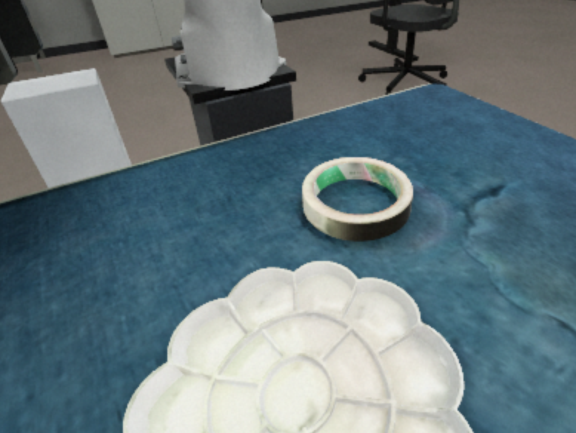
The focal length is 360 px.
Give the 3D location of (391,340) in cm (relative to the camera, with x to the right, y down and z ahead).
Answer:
(6.4, 7.1, 22.6)

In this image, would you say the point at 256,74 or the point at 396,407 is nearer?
the point at 396,407

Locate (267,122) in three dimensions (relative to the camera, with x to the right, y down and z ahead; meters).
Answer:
(-0.029, -0.161, 0.593)

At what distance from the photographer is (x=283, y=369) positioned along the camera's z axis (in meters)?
0.226

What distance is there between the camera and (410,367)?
0.717 feet

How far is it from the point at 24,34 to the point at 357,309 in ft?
0.829

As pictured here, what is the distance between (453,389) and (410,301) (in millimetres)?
52

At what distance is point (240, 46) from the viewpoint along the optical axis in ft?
1.673

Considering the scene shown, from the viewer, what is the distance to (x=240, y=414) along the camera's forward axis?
0.212 meters

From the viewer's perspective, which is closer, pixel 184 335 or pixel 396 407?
pixel 396 407

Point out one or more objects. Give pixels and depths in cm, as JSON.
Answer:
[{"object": "masking tape roll", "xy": [372, 223], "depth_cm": 28.3}]

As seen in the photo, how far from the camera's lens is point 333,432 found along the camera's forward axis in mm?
200

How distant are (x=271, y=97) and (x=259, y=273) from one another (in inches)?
14.98

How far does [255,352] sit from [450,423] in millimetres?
112

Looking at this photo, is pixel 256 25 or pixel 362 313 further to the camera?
pixel 256 25

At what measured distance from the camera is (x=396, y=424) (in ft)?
0.651

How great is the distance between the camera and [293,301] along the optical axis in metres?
0.257

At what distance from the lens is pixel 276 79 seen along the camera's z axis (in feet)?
1.848
